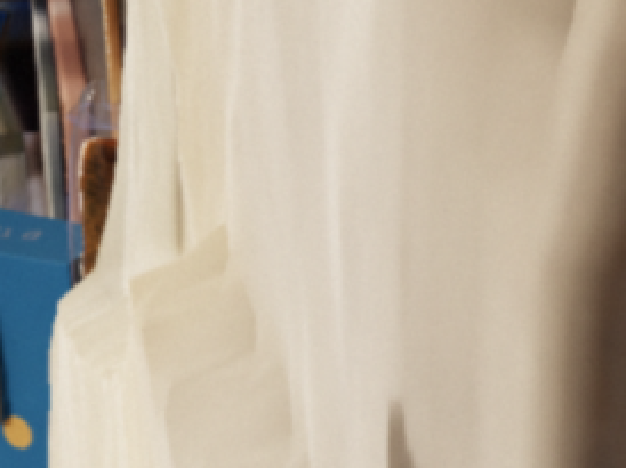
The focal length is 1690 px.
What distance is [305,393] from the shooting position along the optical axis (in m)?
0.145

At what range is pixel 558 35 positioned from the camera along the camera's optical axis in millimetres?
76

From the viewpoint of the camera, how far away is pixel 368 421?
108mm

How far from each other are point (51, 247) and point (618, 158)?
0.535 meters

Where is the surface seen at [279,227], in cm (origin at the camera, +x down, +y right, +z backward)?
(-0.1, -0.3, -15.3)

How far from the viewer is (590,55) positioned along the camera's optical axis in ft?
0.240

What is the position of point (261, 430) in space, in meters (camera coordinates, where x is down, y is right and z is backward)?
(0.018, -0.005, -0.155)

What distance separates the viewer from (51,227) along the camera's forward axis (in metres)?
0.614

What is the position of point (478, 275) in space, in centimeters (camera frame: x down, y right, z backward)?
(0.2, 0.8, -8.1)

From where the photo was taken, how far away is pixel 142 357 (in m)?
0.184

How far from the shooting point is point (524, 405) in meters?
0.076

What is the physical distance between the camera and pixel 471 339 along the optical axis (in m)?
0.082

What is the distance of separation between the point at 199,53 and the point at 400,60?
0.140 metres

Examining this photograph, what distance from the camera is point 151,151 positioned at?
0.284 metres
